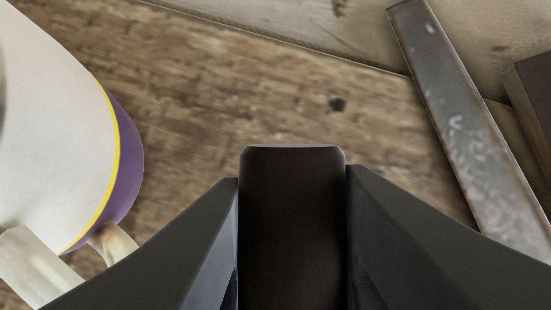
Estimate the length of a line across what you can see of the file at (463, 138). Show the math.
Real size ≈ 2.0 cm
Edges: (443, 150), (495, 122)
Size in pixels = sqrt((495 - 443)^2 + (150 - 122)^2) = 59 px
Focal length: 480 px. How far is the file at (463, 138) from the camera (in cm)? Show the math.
Depth = focal length * real size / size in pixels = 480 * 2.0 / 59 = 16.3 cm
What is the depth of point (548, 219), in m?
0.162
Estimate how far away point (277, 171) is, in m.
0.066
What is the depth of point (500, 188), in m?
0.165
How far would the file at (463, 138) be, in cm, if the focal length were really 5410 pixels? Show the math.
Depth = focal length * real size / size in pixels = 5410 * 2.0 / 59 = 183.4 cm
